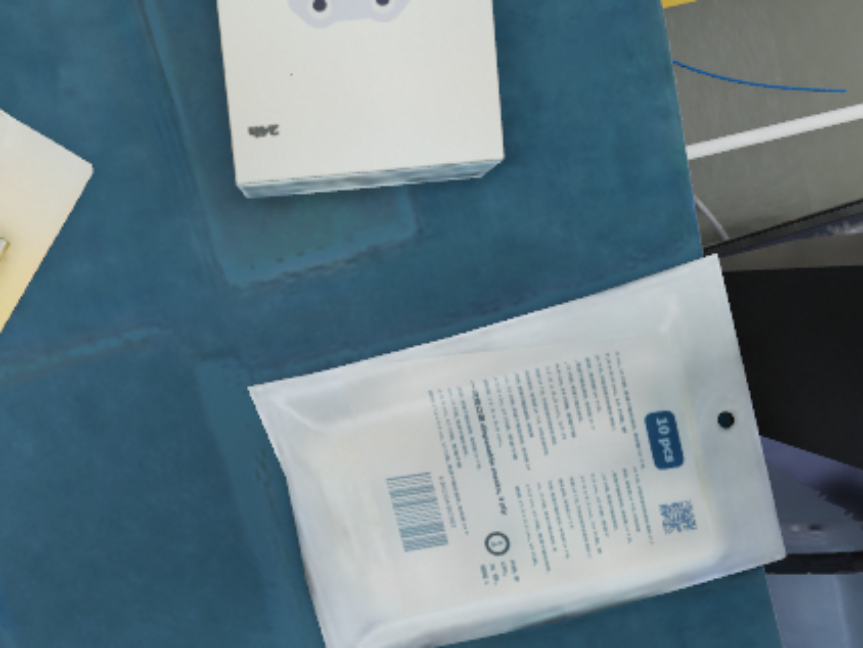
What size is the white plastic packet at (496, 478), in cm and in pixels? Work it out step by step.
Actual span ≈ 25.0 cm
Edges: (298, 535), (752, 405)
Apparent span = √((752 - 298)² + (535 - 405)²) = 472 px
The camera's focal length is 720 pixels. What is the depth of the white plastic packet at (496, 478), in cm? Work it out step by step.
Distance from the camera = focal length · actual span / apparent span = 720 · 25.0 / 472 = 38.1 cm
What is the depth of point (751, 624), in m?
0.398
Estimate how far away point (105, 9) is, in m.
0.355
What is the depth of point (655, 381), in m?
0.374
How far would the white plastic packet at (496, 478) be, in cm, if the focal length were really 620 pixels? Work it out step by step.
Distance from the camera = focal length · actual span / apparent span = 620 · 25.0 / 472 = 32.8 cm
